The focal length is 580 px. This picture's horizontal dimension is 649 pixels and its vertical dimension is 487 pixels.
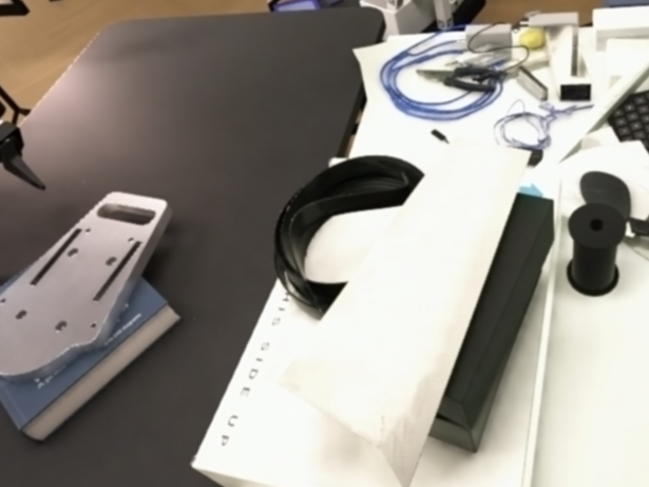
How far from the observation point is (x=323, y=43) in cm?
117.7

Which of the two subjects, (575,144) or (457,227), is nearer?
(457,227)

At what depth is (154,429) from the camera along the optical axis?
78.1cm

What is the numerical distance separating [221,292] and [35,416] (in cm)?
24.8

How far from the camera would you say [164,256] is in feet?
3.116

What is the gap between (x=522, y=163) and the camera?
0.535 meters

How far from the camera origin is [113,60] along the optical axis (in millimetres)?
1348

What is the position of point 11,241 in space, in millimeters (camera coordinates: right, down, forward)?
(-492, -14, 1072)

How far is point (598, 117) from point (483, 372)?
1.766 ft

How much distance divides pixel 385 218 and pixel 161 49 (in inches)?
32.24

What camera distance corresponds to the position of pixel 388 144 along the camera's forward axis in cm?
98.9

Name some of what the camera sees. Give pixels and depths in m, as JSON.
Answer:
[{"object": "blue book", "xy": [62, 400], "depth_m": 0.811}, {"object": "coiled black strap", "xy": [343, 189], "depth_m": 0.759}, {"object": "white sheet", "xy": [394, 390], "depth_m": 0.455}, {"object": "blue cable coil", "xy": [395, 99], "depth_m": 1.034}]

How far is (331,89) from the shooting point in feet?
3.544

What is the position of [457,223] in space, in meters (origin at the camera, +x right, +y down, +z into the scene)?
(0.124, -0.020, 0.523)

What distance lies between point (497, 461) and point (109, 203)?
2.257 feet

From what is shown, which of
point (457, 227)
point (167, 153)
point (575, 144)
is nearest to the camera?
point (457, 227)

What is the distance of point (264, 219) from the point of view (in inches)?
36.76

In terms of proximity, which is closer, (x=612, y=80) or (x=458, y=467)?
(x=458, y=467)
